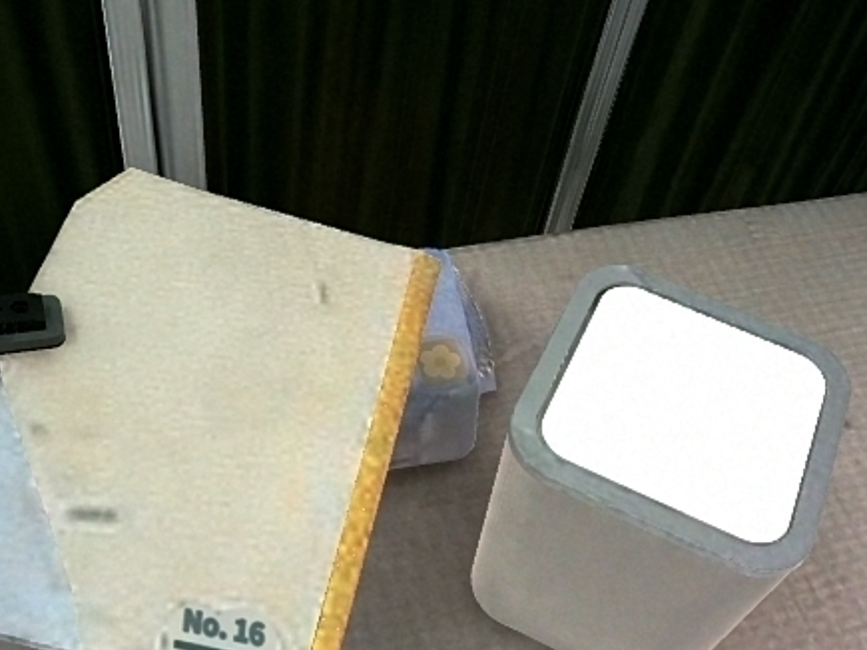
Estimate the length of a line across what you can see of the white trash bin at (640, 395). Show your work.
Real size: about 13.8 cm
Edge pixels: (508, 425), (810, 549)
Size in pixels = sqrt((810 - 508)^2 + (549 - 425)^2) = 326 px
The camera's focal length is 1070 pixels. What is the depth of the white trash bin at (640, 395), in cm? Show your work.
Distance from the camera = focal length * real size / size in pixels = 1070 * 13.8 / 326 = 45.3 cm
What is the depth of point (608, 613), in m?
0.53
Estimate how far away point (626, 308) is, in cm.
53.1
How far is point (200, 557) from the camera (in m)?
0.37
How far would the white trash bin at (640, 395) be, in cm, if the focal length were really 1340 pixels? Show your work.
Distance from the camera = focal length * real size / size in pixels = 1340 * 13.8 / 326 = 56.7 cm
